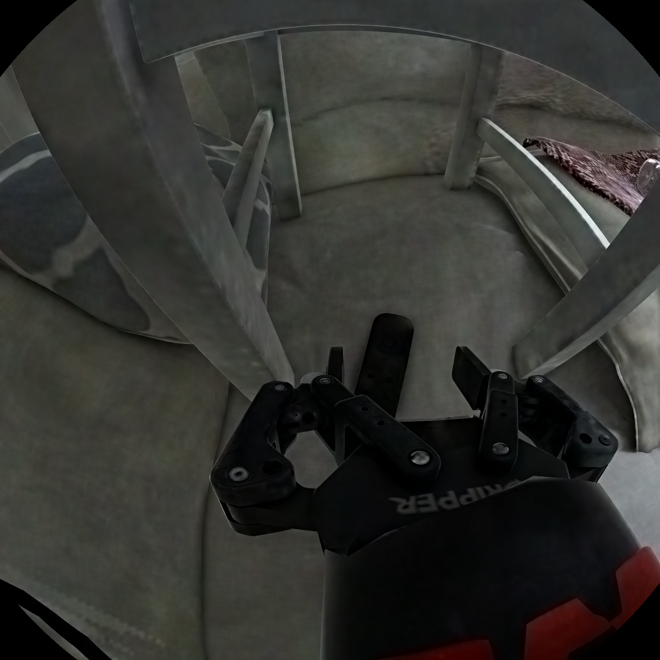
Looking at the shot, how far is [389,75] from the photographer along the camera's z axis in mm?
254

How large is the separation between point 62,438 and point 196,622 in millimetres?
146

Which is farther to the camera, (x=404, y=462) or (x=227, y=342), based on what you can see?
(x=227, y=342)

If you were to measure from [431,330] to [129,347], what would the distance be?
239mm

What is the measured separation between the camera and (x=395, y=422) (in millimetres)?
83

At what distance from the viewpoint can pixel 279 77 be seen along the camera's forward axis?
0.656 feet

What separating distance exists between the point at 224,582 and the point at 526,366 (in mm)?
269

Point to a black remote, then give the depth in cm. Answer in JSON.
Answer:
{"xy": [372, 381], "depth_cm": 21.1}

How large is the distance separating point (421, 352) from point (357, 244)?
0.133 m

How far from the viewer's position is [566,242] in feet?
0.638

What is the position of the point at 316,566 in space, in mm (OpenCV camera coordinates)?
(-7, 125, 116)

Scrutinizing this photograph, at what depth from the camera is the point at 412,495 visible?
0.208 ft

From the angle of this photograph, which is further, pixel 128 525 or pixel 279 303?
pixel 279 303

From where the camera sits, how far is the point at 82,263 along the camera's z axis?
0.453ft

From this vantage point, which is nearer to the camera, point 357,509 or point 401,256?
point 357,509

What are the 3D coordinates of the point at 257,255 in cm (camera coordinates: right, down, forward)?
(-6.0, -6.2, 22.7)

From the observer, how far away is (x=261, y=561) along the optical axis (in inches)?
4.89

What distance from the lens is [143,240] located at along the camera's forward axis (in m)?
0.068
